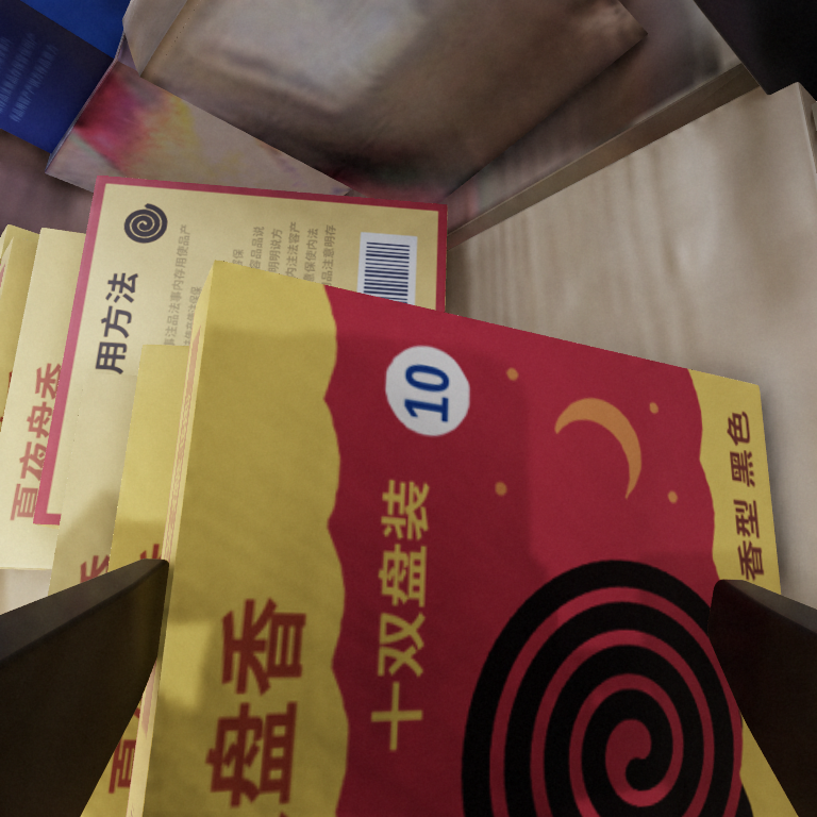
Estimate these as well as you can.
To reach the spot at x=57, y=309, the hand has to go left.
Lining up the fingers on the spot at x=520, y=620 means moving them 1.5 centimetres to the right and 1.1 centimetres down.
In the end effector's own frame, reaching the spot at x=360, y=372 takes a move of 1.4 centimetres to the left, 3.4 centimetres up and 2.1 centimetres forward.
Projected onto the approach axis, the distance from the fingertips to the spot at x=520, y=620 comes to 1.2 centimetres.
